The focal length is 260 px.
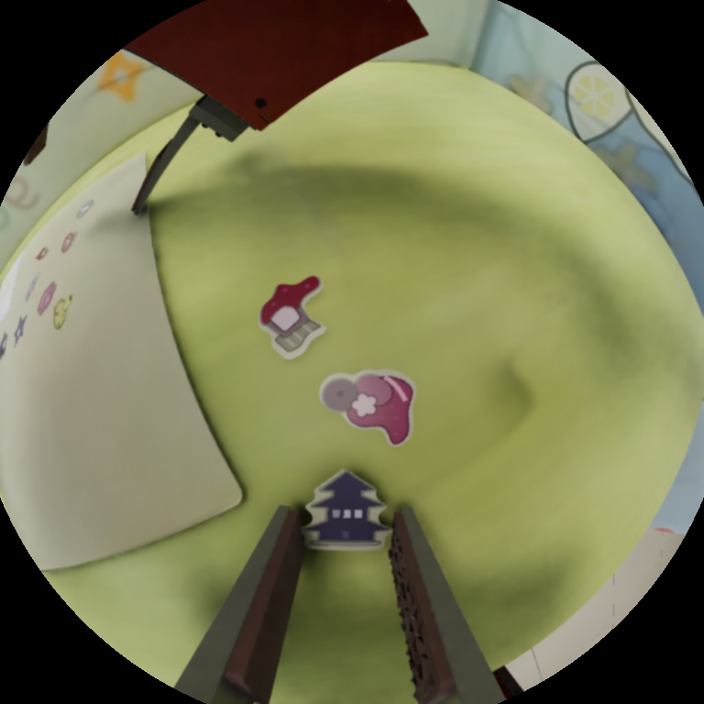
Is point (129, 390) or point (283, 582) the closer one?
point (283, 582)

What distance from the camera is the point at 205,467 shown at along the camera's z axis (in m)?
0.077

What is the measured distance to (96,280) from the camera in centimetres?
9.7

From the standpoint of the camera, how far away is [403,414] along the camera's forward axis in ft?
0.283

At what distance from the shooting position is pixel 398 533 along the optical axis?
2.28 inches

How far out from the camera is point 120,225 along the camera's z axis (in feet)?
0.364

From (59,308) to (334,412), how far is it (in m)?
0.185

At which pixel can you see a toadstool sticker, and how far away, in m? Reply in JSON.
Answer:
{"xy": [284, 327], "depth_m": 0.095}

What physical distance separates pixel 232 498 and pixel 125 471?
0.173 feet

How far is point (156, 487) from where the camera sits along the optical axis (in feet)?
0.235

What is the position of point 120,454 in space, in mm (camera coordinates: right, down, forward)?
(-97, 43, 73)

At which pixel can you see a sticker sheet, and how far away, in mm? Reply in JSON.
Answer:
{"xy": [84, 430], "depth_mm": 73}

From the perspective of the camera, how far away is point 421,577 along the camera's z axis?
1.51 inches

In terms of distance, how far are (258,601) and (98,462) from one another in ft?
0.340

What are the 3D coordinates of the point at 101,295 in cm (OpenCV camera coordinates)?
(-13.6, -3.1, 9.4)

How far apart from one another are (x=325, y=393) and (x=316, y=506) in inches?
1.48

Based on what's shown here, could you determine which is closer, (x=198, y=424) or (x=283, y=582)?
(x=283, y=582)

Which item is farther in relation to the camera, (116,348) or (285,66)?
(116,348)

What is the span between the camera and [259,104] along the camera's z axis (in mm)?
61

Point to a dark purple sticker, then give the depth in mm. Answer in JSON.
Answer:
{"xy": [345, 522], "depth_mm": 66}
